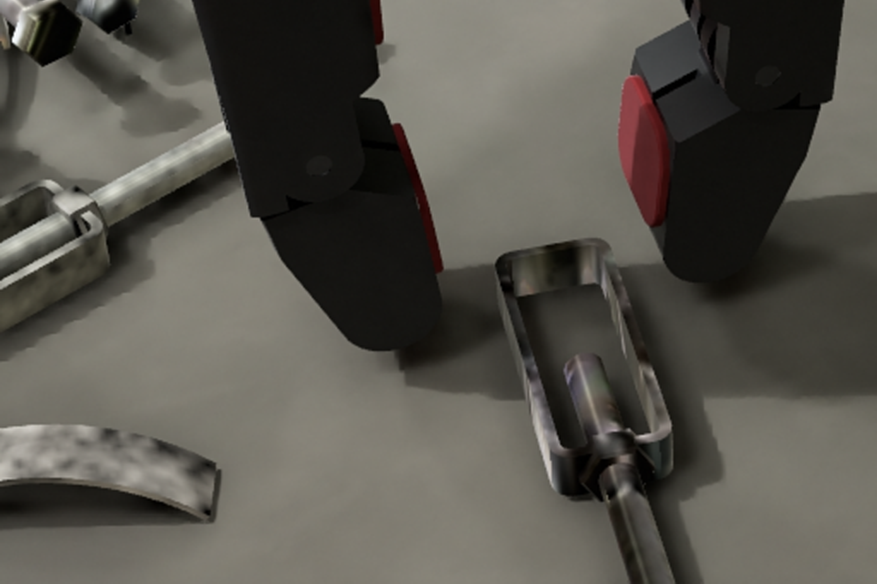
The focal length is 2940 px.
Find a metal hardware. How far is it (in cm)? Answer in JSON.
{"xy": [617, 470], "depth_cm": 67.5}
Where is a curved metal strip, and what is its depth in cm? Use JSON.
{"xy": [24, 452], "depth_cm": 67.9}
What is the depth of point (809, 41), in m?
0.69
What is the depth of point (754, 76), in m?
0.69
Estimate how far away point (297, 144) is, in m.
0.66
